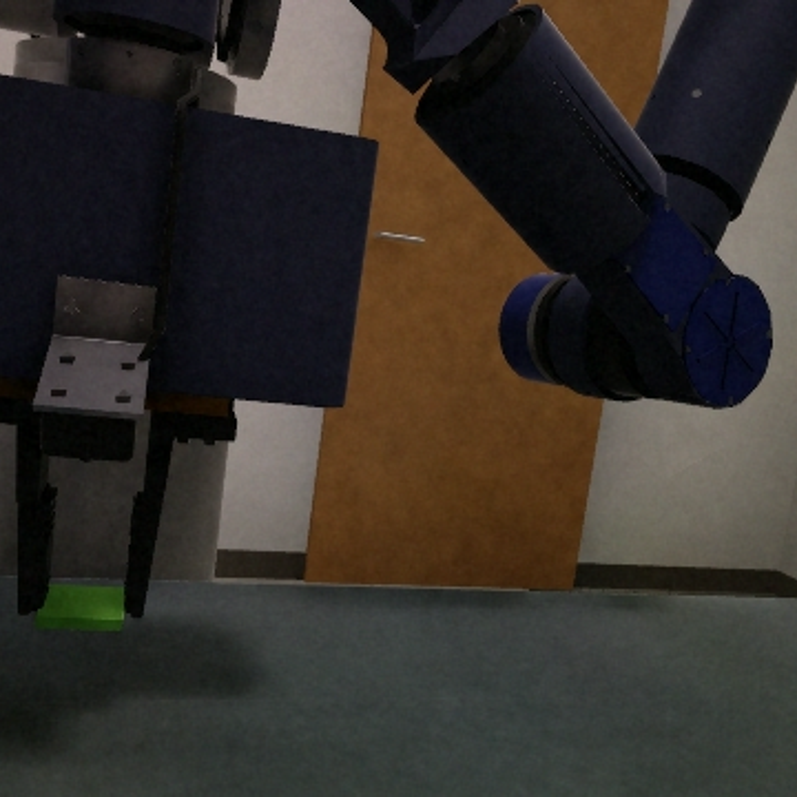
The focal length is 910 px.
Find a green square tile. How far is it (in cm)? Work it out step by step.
Location: (71, 603)
Edge pixels: (44, 606), (123, 609)
Apparent size = sqrt((123 - 44)**2 + (609 - 606)**2) = 79 px
Actual size ~ 2.5 cm
Depth = focal length * actual size / apparent size = 910 * 2.5 / 79 = 28.8 cm
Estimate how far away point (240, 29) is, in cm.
52.0
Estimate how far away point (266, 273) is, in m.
0.271
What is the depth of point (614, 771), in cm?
30.8
